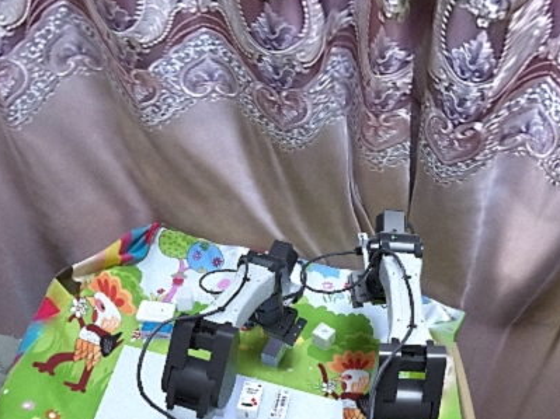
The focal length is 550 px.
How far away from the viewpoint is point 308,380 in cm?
120.3

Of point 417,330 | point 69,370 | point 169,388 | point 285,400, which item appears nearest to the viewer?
point 417,330

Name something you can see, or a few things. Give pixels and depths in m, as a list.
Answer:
- colourful cloth (104, 259): 1.366 m

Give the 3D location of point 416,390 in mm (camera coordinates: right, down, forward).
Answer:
(186, 251, 717)

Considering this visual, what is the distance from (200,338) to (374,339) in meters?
0.592

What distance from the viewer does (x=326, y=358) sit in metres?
1.253

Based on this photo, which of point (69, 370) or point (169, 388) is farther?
point (69, 370)

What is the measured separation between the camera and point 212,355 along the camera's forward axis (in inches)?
31.02

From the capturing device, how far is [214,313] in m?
0.825

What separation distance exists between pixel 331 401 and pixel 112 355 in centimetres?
50.2

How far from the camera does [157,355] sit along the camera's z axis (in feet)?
4.107

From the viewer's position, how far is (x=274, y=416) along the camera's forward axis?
1.093m

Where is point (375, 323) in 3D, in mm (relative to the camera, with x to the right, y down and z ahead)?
(236, 286, 1315)

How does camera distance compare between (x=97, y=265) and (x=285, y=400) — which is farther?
(x=97, y=265)

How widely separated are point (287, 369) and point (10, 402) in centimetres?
54.6

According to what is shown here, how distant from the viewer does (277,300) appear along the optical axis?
1.049m

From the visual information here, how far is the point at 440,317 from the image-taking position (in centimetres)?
127.4

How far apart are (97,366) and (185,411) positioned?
0.512 metres
